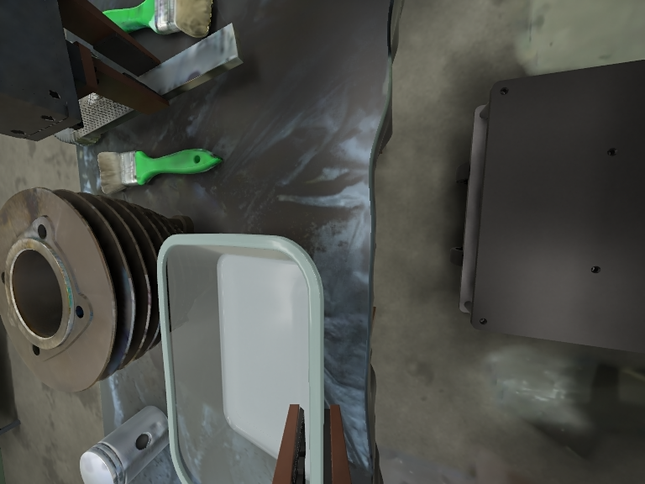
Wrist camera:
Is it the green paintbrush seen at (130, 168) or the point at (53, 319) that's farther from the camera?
green paintbrush seen at (130, 168)
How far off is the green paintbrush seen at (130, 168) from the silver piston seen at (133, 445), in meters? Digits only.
0.311
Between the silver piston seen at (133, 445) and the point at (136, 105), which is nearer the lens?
point at (136, 105)
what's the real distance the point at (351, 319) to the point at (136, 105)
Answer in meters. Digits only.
0.266
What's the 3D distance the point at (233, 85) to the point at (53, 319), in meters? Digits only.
0.237
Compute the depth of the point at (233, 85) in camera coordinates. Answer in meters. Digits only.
0.212
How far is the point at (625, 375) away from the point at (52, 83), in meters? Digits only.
1.302
